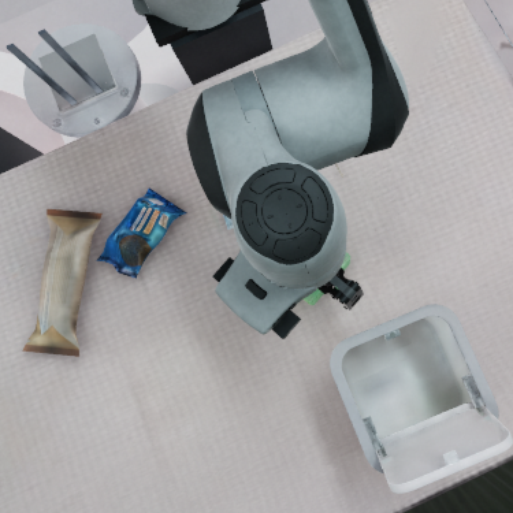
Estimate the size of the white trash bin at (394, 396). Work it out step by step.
True size ~ 16.3 cm
Edges: (386, 321), (450, 474)
Size in pixels = sqrt((450 - 386)**2 + (474 - 321)**2) = 166 px
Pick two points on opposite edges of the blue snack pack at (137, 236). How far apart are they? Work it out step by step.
True size ~ 11.1 cm
Edges: (115, 267), (166, 199)
Size in pixels = sqrt((166 - 115)**2 + (267 - 199)**2) = 85 px
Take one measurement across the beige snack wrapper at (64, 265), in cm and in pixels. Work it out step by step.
True size ~ 18.6 cm
Edges: (50, 354), (73, 210)
Size in pixels = sqrt((73 - 50)**2 + (354 - 210)**2) = 146 px
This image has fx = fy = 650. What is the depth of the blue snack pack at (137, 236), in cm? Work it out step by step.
Distance = focal length * true size / size in pixels = 650 * 11.1 / 85 = 84.9 cm
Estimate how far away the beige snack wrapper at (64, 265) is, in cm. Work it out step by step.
Distance = focal length * true size / size in pixels = 650 * 18.6 / 146 = 82.8 cm
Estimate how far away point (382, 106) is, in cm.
50.2
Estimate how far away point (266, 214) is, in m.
0.454
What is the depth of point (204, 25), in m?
0.896
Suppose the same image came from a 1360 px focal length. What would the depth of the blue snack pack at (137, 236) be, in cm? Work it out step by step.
Distance = focal length * true size / size in pixels = 1360 * 11.1 / 85 = 177.6 cm
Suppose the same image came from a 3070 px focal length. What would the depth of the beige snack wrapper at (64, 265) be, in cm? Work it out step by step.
Distance = focal length * true size / size in pixels = 3070 * 18.6 / 146 = 391.1 cm
